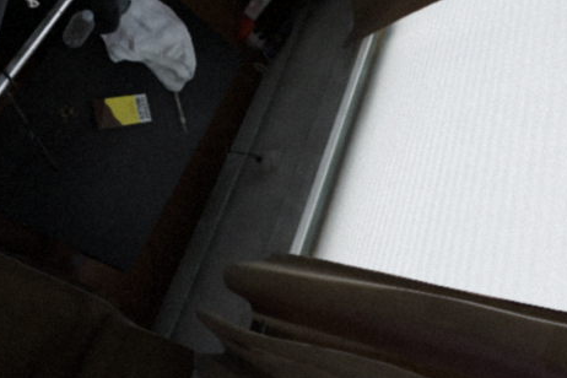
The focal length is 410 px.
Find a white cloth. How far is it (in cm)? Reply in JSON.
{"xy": [151, 25], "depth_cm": 134.6}
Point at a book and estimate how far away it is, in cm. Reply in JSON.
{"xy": [128, 112], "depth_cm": 130.7}
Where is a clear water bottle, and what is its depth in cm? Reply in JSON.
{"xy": [73, 30], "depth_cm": 113.4}
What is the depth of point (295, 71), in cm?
205.4
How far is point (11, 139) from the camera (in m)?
1.13
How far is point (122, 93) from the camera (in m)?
1.32
